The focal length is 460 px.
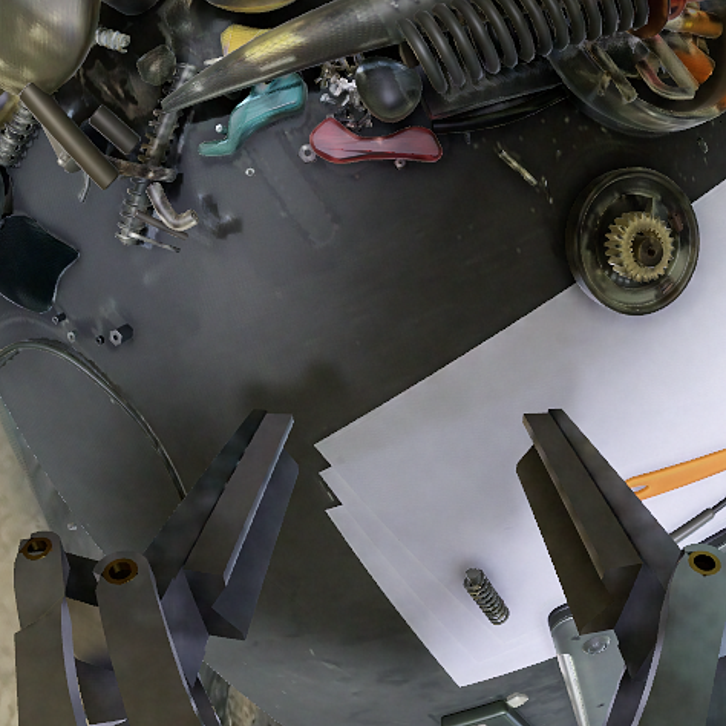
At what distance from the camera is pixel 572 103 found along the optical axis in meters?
0.17

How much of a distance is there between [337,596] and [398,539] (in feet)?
0.21

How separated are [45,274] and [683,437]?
1.196 feet

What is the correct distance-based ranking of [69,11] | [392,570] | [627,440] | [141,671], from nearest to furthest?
[141,671] → [69,11] → [627,440] → [392,570]

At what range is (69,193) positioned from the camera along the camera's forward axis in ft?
0.64

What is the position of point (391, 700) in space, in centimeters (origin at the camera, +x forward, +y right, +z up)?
(32.0, 1.8, -28.6)

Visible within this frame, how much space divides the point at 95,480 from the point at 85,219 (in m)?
0.16

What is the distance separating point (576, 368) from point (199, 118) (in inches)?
8.42

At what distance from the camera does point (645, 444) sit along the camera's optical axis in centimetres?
22.2

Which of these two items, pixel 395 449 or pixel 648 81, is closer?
pixel 648 81

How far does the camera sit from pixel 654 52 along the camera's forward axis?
0.441 ft

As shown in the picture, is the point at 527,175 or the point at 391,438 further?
the point at 391,438

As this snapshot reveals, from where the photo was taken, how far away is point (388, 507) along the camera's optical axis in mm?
242

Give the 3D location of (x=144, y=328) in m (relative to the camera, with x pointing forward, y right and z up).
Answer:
(0.218, -0.111, 0.016)

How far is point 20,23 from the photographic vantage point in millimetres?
84

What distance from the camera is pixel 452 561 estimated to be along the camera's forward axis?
10.03 inches

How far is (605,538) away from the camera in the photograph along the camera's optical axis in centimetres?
7.3
